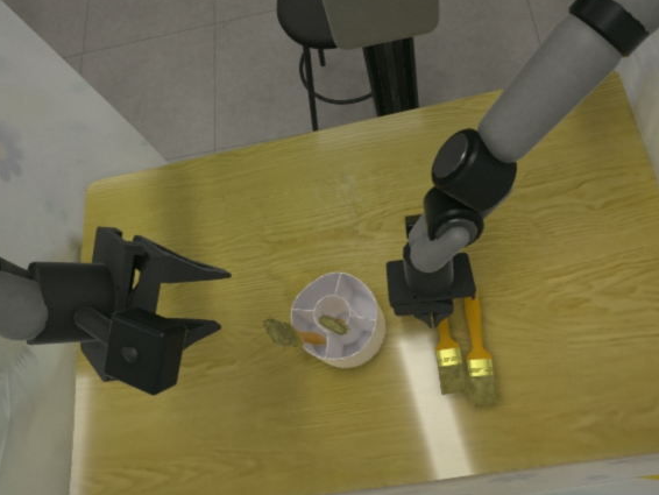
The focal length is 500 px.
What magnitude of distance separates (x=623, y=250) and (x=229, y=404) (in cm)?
64.6

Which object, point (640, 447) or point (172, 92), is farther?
point (172, 92)

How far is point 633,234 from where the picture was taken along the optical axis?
0.75 m

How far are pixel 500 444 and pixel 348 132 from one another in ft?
1.87

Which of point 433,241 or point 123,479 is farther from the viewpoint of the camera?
point 123,479

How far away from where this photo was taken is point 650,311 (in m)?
0.71

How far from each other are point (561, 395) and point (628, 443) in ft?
0.32

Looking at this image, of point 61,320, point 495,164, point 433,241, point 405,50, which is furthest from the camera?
point 405,50

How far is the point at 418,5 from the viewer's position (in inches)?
29.02

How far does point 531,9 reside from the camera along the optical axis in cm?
179.4

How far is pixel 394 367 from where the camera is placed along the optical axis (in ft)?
2.49

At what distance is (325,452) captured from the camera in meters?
0.74

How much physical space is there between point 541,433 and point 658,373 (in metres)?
0.18

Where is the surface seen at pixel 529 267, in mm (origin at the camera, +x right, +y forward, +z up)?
(307, 766, -30)

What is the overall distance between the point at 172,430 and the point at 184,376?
3.27 inches

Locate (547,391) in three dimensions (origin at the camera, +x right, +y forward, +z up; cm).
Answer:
(30.9, 70.2, -20.4)

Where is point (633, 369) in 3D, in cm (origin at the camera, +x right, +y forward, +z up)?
(42.4, 68.8, -17.0)

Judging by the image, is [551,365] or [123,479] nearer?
[551,365]

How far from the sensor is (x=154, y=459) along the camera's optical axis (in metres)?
0.79

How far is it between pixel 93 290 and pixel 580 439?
64.2 centimetres

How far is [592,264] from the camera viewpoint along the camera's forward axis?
0.75 meters

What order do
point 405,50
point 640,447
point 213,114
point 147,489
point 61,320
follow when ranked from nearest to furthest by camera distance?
point 61,320 < point 640,447 < point 147,489 < point 405,50 < point 213,114

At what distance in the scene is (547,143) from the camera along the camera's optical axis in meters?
0.83
